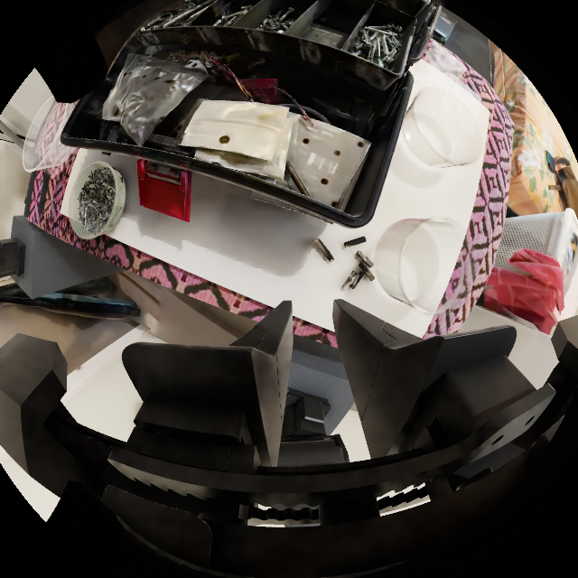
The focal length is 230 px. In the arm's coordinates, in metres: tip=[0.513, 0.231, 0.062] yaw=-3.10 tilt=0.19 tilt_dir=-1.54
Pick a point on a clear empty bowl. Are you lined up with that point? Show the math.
Clear empty bowl: pixel (445, 254)
Where the gripper would land: (299, 272)
Offset right in the image ≈ 0.166 m
Offset up in the image ≈ 0.021 m
Image right, in the arm's axes = (cos(yaw), sin(yaw)) = (cos(-3.10), sin(-3.10)) = (-0.999, -0.042)
Image up, in the arm's axes = (-sin(yaw), cos(yaw)) = (0.042, -0.999)
Move = offset right × image right + offset up × image up = 0.166 × (-0.999, -0.042) + 0.021 × (0.042, -0.999) = (-0.165, -0.028) m
Goal = tip + move = (0.513, 0.231) + (-0.165, -0.028) = (0.348, 0.203) m
Distance to move = √((-0.165)² + (-0.028)²) = 0.167 m
Lined up (within 0.02 m)? 0.167 ≥ 0.02, so no
